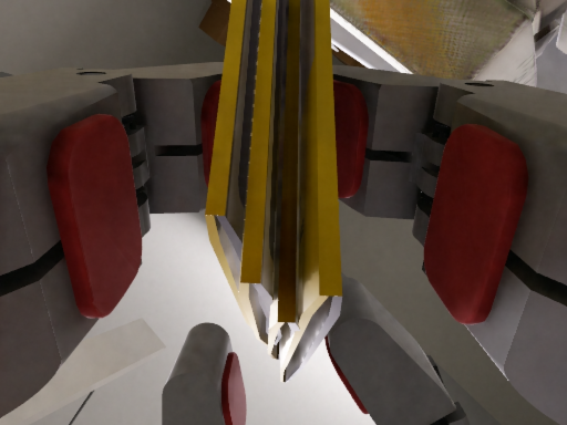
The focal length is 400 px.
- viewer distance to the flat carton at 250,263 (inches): 1.4
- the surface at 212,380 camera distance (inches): 5.4
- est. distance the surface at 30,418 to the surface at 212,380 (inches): 37.1
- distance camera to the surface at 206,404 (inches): 5.5
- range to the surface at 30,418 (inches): 33.1
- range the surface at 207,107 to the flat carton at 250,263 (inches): 2.8
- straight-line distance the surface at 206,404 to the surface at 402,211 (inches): 3.7
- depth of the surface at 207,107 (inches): 3.8
